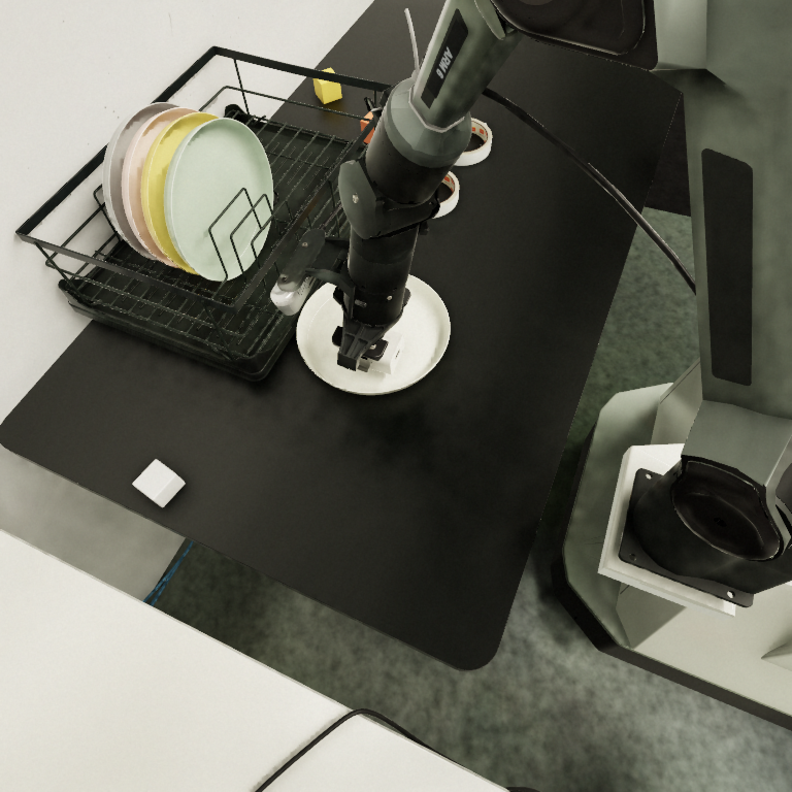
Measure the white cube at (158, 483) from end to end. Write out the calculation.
True size ≈ 4.0 cm
Opposite edges: (144, 470), (173, 496)
Apparent size = √((173 − 144)² + (496 − 470)²) = 39 px
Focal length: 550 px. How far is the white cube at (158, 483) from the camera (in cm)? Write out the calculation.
Depth = focal length × true size / apparent size = 550 × 4.0 / 39 = 56.4 cm
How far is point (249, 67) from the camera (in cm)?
88.8
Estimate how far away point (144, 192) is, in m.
0.583
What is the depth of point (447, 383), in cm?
64.3
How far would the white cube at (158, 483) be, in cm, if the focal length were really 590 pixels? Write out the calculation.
Depth = focal length × true size / apparent size = 590 × 4.0 / 39 = 60.5 cm
